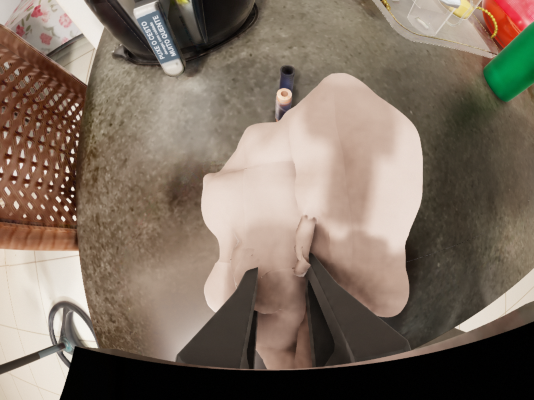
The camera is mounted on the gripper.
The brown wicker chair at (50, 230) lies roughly 31.5 cm from the fingertips.
